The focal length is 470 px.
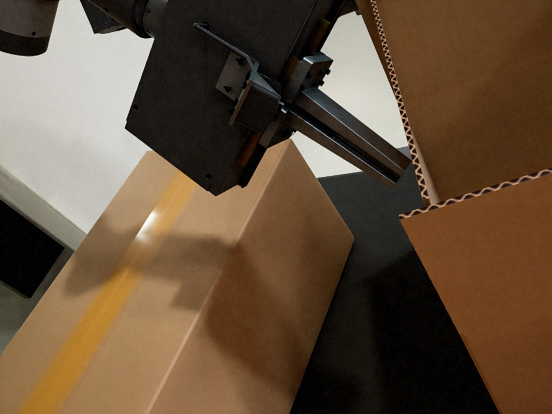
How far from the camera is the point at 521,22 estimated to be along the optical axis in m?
0.387

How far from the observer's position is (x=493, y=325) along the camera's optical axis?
10.95 inches

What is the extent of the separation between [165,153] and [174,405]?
211 mm

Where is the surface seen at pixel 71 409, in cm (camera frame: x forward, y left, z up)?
(40.6, 17.6, -17.5)

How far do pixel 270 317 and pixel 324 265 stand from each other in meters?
0.112

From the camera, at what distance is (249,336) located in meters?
0.462

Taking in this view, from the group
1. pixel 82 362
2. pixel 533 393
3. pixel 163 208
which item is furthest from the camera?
pixel 163 208

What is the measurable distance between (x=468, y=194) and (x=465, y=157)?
0.318 metres

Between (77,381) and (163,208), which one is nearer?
(77,381)

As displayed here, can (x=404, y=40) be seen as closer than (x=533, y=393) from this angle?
No

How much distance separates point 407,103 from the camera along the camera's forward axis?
1.464 feet

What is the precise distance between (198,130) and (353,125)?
0.322 feet

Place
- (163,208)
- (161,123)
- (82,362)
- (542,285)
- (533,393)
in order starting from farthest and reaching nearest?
(163,208) → (82,362) → (533,393) → (161,123) → (542,285)

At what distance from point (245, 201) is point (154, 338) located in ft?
0.510

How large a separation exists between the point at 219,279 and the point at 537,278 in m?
0.261

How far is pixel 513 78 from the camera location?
0.425 meters

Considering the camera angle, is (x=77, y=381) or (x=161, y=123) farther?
(x=77, y=381)

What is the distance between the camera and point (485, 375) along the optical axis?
1.070ft

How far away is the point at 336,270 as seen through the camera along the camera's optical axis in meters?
0.589

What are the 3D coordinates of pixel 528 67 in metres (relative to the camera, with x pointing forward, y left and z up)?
(0.416, -0.222, 0.123)

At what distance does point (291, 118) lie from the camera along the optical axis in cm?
28.1

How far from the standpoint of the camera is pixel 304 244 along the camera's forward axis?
1.750 ft

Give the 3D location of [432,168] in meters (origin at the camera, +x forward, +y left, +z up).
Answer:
(0.504, -0.168, 0.041)
